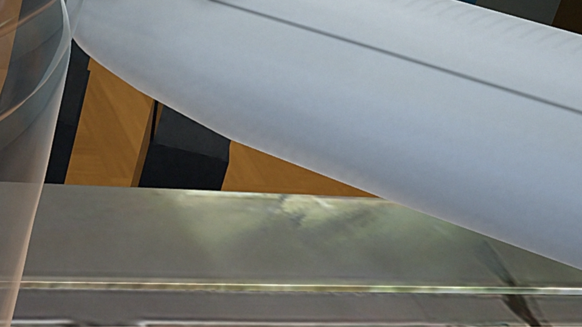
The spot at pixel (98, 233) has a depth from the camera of 63.7 cm.
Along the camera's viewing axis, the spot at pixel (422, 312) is 65.4 cm out.
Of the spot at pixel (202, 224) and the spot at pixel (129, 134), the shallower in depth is the spot at pixel (202, 224).
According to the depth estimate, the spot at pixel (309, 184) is 217.7 cm from the camera.
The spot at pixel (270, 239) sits 67.3 cm from the camera.
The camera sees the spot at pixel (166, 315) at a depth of 59.8 cm.
